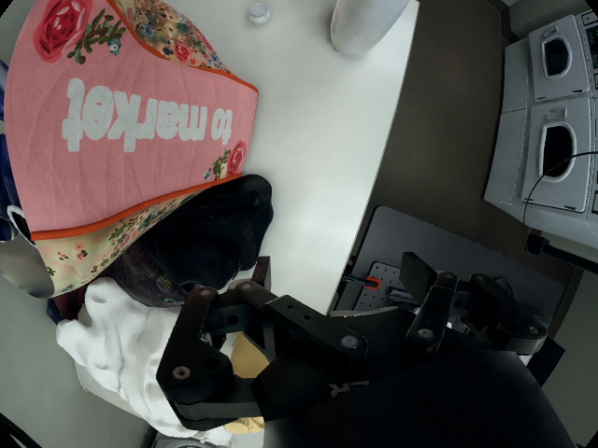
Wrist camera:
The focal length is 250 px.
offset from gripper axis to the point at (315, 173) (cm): right by 1.4 and up by 3.7
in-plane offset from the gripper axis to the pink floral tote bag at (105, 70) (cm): left by 18.5 and up by 15.6
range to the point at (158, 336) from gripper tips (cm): 40.2
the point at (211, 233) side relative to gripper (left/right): left
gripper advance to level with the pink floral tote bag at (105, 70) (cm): 1.1
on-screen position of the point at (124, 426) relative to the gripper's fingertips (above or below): below
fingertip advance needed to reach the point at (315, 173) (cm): 33.2
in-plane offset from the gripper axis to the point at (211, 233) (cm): left by 17.3 and down by 6.0
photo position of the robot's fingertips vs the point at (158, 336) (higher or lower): higher
